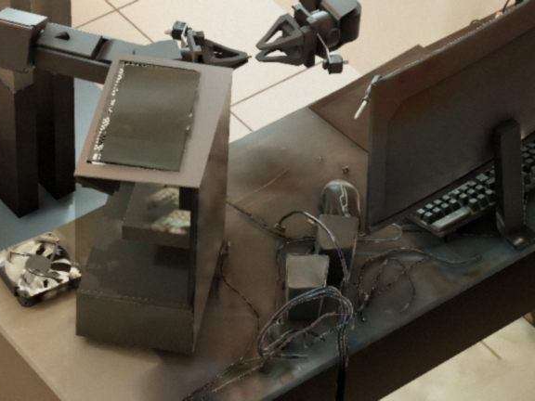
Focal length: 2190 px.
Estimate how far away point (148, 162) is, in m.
3.400
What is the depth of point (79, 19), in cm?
544.0
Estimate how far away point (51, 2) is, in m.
4.251
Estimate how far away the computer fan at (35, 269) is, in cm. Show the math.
Actual size: about 12.5 cm
Edges: (4, 282), (71, 256)
Apparent size = sqrt((71 - 4)^2 + (282 - 256)^2) = 72 px
Distance from the camera = focal length * actual size / apparent size = 2190 * 12.5 / 72 = 380.2 cm
